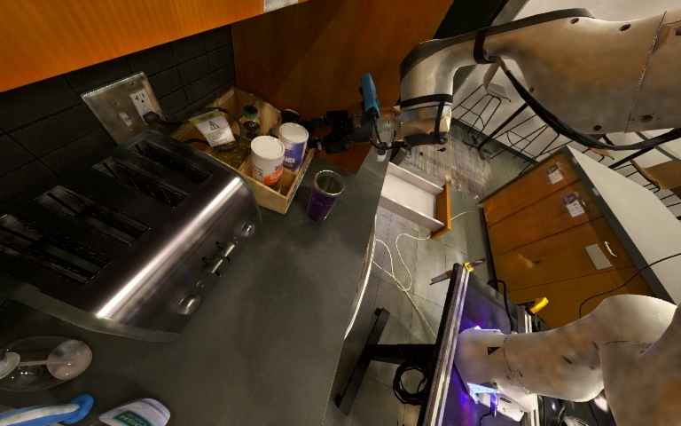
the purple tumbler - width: 72 mm
